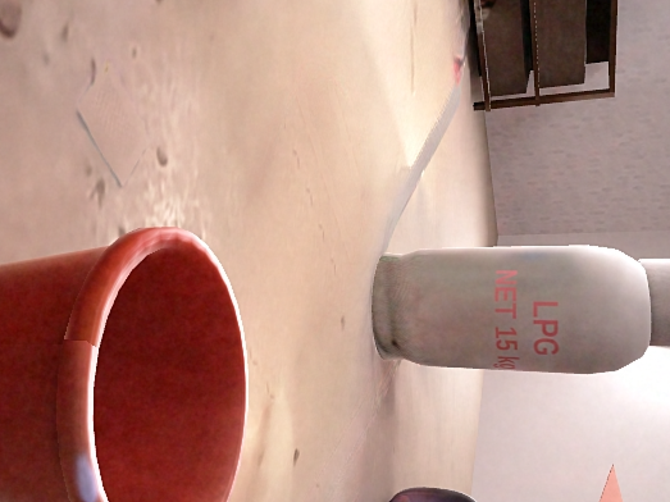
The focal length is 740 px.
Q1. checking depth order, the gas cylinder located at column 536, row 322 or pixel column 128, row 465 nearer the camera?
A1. pixel column 128, row 465

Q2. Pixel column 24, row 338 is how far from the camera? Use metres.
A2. 0.418

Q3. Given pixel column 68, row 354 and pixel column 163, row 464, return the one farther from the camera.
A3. pixel column 163, row 464

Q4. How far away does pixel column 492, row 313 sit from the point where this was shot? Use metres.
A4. 1.666

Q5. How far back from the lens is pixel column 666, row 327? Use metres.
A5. 1.638

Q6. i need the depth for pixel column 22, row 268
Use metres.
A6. 0.475

